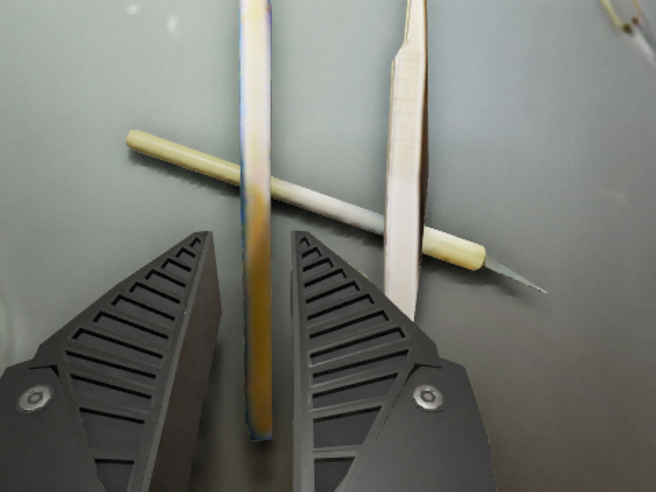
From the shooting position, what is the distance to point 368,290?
95mm

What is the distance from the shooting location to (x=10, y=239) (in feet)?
0.40

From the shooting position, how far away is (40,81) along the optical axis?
0.406ft

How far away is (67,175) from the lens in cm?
12.6

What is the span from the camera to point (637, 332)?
0.16 metres

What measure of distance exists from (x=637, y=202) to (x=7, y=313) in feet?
0.66

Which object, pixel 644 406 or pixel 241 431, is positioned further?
pixel 644 406

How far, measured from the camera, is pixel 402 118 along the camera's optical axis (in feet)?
0.45

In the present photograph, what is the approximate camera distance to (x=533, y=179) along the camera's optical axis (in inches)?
6.06

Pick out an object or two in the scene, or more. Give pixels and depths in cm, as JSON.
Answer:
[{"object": "cream precision knife", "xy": [152, 142], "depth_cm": 12.3}, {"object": "iridescent tweezers", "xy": [260, 81], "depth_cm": 12.8}]

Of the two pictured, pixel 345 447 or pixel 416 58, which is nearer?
pixel 345 447

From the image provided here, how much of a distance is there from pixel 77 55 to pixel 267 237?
0.08m

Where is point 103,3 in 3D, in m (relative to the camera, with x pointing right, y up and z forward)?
(-0.065, 0.070, 0.127)

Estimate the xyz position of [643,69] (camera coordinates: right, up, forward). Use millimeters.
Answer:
(104, 59, 161)

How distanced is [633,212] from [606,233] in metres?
0.01

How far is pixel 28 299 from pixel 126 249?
31 mm

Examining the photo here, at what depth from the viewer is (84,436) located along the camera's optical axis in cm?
6.5

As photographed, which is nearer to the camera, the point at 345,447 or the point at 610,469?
the point at 345,447
